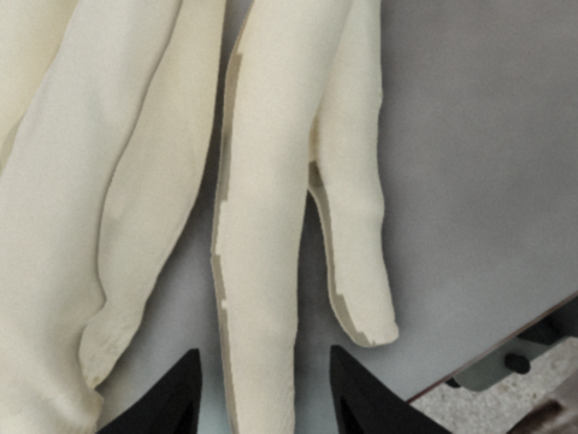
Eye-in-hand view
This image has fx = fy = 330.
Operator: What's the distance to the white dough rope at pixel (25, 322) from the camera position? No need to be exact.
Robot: 9 cm
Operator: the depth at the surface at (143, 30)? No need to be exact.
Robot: 11 cm
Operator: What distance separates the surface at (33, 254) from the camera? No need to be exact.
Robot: 10 cm
